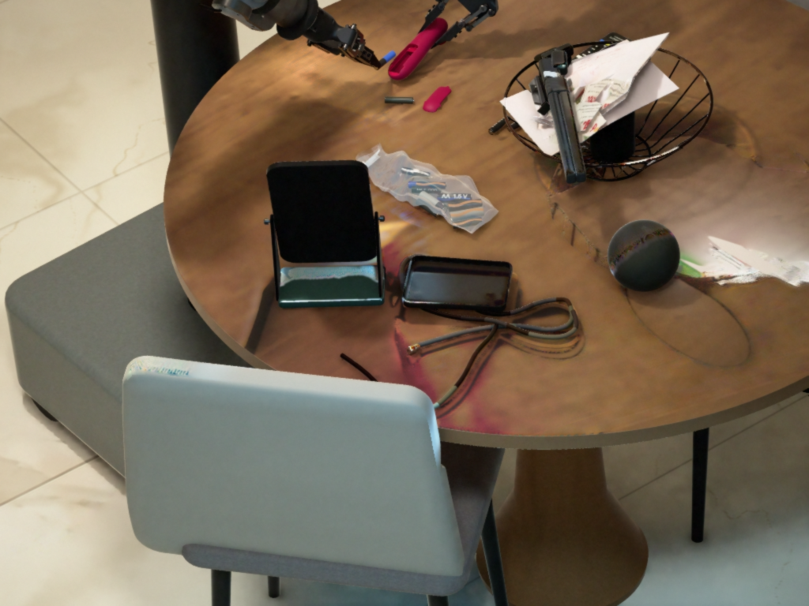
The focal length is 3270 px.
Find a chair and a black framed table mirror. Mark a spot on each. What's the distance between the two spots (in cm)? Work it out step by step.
Chair: at (233, 435), depth ≈ 442.8 cm
Black framed table mirror: at (299, 193), depth ≈ 448.5 cm
Offset across the image ≈ 34.1 cm
Depth offset = 448.5 − 442.8 = 5.7 cm
Distance = √(offset across the image² + depth offset²) = √(34.1² + 5.7²) = 34.6 cm
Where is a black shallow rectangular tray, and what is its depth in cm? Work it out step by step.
Location: (449, 285)
Edge pixels: (405, 280), (509, 288)
Size in pixels = √((509 − 405)² + (288 − 280)²) = 104 px
Actual size ≈ 14.9 cm
Depth = focal length × actual size / size in pixels = 3270 × 14.9 / 104 = 468.5 cm
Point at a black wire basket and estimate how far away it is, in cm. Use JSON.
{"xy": [647, 162], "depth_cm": 481.0}
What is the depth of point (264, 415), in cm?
436.6
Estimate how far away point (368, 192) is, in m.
4.483
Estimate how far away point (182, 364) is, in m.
4.360
